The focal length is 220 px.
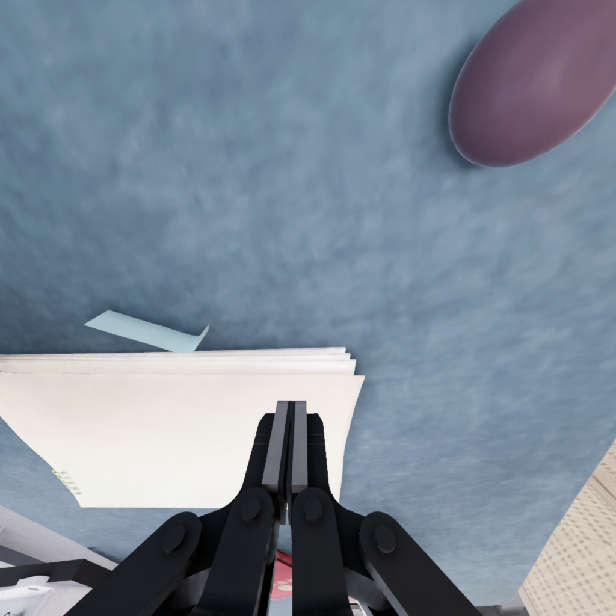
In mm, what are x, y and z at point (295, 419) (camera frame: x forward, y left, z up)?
(91, 5, -46)

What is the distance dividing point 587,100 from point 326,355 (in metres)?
0.152

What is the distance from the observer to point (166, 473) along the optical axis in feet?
0.757

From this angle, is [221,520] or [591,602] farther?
[591,602]

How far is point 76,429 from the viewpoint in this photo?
188 mm

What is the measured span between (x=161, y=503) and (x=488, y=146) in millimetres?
410

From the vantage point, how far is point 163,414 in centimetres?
17.8

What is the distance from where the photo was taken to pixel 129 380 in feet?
0.517

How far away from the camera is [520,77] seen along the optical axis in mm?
66

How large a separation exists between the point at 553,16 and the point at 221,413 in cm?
24.3

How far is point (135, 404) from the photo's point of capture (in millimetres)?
172

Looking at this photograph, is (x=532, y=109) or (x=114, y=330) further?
(x=114, y=330)

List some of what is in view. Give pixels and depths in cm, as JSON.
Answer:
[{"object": "light blue bent strip", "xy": [156, 335], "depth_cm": 14.5}]

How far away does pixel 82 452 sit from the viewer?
0.680 ft

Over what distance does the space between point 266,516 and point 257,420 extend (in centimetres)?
13.1

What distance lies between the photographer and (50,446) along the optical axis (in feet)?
0.672

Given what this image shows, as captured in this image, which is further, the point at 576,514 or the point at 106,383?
the point at 576,514

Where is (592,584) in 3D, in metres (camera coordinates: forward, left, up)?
(0.603, -0.772, -0.751)
